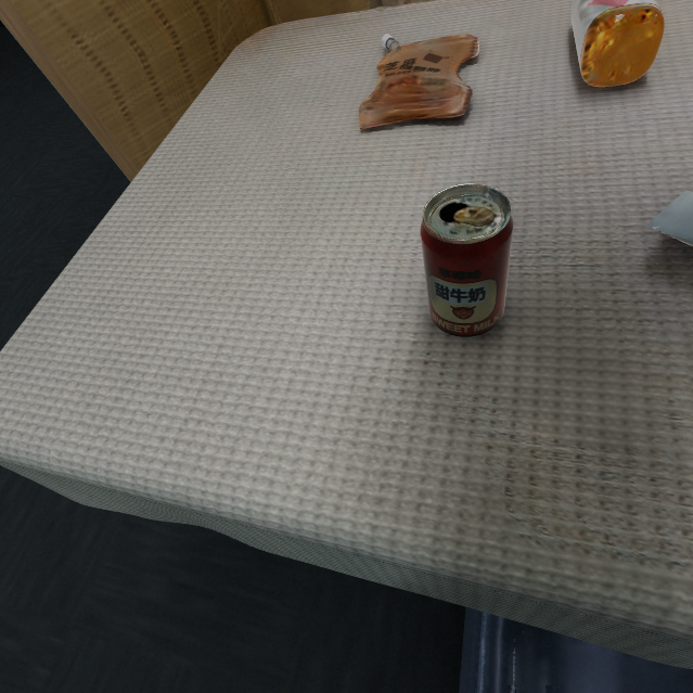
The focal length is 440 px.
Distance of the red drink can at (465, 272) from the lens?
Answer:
Its depth is about 0.254 m.
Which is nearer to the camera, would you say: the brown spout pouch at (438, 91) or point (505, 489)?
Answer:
Point (505, 489), it seems.
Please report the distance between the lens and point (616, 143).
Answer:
Roughly 0.383 m.
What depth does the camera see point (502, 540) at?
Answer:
Around 0.231 m.
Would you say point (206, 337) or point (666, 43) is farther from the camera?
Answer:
Point (666, 43).
